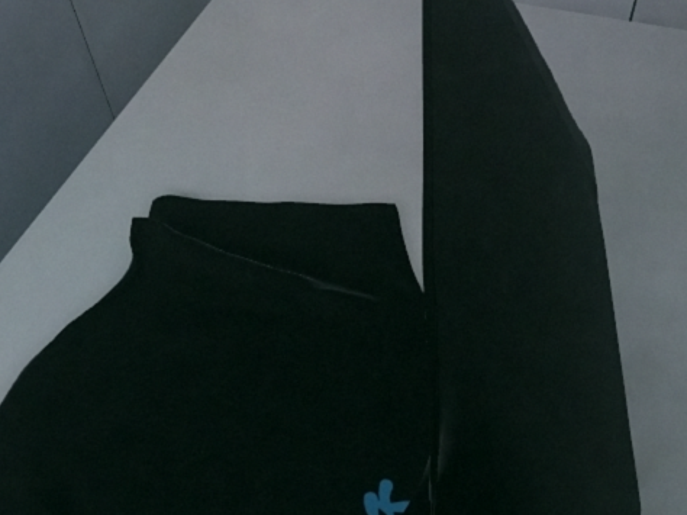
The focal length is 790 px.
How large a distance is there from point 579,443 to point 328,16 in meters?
0.564

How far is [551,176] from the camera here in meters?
0.259

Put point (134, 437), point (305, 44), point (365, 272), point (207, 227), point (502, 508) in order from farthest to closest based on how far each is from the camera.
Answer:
point (305, 44), point (207, 227), point (365, 272), point (134, 437), point (502, 508)

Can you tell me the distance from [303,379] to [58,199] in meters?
0.235

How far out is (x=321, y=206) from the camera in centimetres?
54.1

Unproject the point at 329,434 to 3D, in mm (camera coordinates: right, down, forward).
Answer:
(-7, 97, 432)

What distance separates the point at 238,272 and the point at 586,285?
0.869 ft

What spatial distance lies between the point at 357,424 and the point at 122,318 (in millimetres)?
163

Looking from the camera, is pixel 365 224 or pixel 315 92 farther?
pixel 315 92

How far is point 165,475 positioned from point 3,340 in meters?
0.145

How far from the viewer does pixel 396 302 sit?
47.9 cm

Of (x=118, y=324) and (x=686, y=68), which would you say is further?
(x=686, y=68)

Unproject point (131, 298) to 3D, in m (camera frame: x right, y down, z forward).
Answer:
(-0.131, 0.025, 0.496)

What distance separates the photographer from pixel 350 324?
0.474m

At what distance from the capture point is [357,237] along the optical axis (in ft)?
1.709

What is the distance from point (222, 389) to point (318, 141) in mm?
221

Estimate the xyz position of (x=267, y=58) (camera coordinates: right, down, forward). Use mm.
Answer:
(-62, -164, 663)

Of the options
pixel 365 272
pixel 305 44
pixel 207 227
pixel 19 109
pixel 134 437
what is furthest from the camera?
pixel 305 44

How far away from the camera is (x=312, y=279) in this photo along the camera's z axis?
49.8 centimetres

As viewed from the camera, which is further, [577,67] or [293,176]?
[577,67]

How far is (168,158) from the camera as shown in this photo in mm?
588

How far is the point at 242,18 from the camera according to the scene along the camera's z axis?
70.3 cm

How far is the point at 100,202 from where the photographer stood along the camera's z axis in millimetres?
561
